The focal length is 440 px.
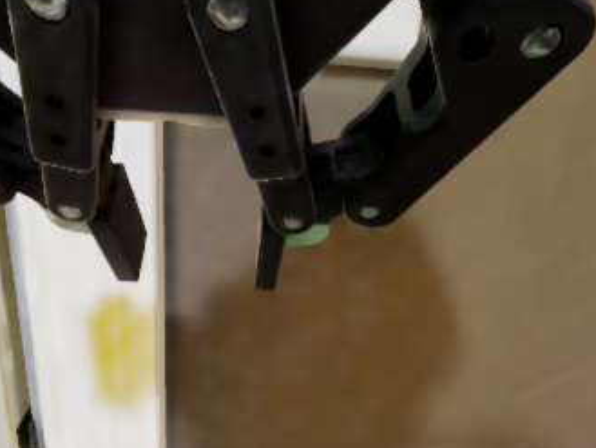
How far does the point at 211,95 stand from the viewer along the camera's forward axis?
0.083m

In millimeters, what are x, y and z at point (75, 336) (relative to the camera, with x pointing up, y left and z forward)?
(-51, 102, 184)

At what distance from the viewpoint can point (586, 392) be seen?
272 millimetres

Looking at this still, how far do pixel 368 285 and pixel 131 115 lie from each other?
6.19 inches

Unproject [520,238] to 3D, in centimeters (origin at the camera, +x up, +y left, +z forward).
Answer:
(-0.9, -10.9, 23.3)

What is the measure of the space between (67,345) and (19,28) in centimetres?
16.1

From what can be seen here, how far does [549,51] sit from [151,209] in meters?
0.141

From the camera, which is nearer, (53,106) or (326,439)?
(53,106)

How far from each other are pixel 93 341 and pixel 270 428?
0.346ft

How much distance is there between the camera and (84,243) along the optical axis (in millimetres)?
175

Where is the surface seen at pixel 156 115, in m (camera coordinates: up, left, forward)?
(0.021, 0.029, 0.087)

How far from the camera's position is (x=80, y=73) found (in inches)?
2.75

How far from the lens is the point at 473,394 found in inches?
9.94

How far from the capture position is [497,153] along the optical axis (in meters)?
0.217

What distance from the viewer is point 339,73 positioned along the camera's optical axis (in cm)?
19.1

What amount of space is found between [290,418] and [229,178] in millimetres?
132

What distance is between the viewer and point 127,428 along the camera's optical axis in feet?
0.640

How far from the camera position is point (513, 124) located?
21.6 cm

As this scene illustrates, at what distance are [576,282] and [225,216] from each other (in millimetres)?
191
